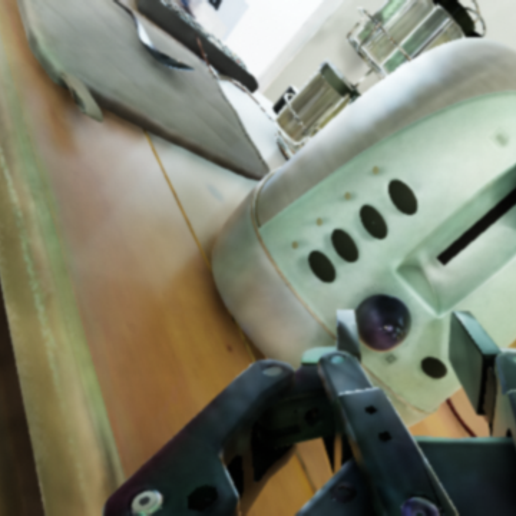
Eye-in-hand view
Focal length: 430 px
**Question:** Is the silver spoon located at (162, 58) left or right of the gripper, and by how much (m)? Roughly is fine.
**Answer:** Left 0.17 m

**Question:** Distance the end effector must still advance to draw level with the wire rack located at (367, 58) (m)? Roughly is fine.
**Answer:** Around 0.34 m

**Question:** How far are the gripper fingertips from the surface at (10, 3) (m)? Roughly is fine.
**Answer:** Around 0.30 m

**Question:** How much higher or lower than the tool line is the silver spoon located at (162, 58), as seen by the wrist camera (m)? Roughly is fine.
**Answer:** Up 0.14 m

**Question:** Ignoring left-right and up-down, how far ahead of the fingers along the gripper's axis is the silver spoon located at (162, 58) (m)? Roughly is fine.
**Answer:** Around 0.21 m

